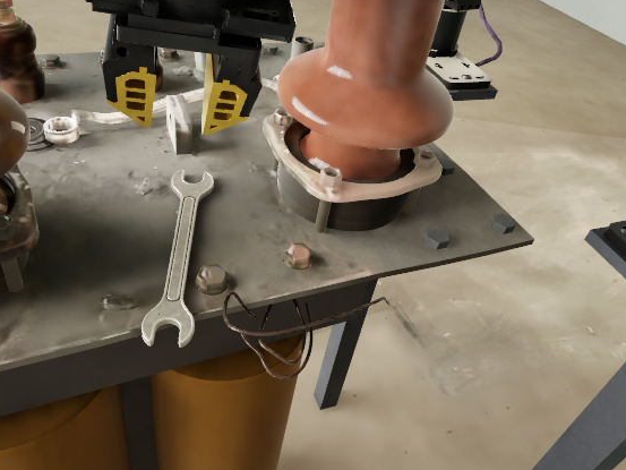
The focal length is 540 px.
<question>How far is the grey metal lug at (181, 124) from me, looking through this camera?</question>
<answer>18.3 inches, roughly.</answer>
<question>camera to the clamp ring at (386, 193) distance pls</question>
<answer>15.9 inches from the camera.</answer>
<question>ok so the silver open end wrench at (171, 299) and the small brown bushing at (14, 73), which one is further away from the camera in this shot</question>
<answer>The small brown bushing sits farther back.</answer>
